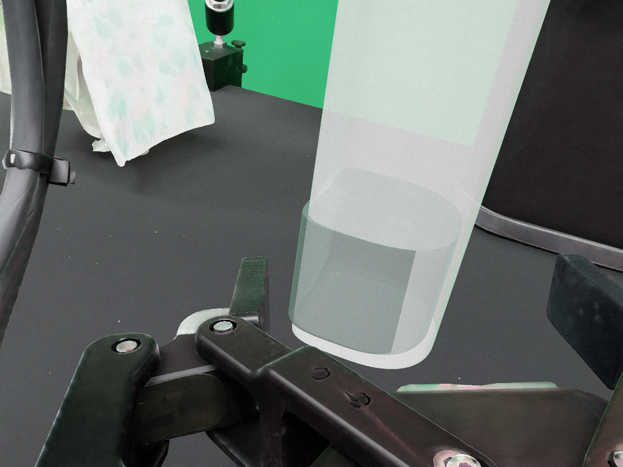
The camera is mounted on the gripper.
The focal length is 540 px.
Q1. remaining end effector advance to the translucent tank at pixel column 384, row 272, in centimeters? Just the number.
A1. 6.3

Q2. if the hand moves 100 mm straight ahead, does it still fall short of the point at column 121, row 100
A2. Yes.

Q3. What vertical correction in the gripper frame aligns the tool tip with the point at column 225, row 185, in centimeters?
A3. 4.5 down

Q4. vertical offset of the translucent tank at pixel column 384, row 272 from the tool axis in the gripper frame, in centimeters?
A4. 3.2 down

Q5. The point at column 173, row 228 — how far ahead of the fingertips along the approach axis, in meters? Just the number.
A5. 0.187

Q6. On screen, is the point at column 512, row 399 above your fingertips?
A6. No.

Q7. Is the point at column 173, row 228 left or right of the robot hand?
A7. left

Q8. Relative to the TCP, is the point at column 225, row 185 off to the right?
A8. No.

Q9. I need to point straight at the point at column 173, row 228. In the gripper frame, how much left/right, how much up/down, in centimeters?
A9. 11.6 left; 5.6 down

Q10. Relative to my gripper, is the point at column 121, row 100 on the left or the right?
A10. left

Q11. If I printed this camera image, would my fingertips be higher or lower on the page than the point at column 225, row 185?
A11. Lower.

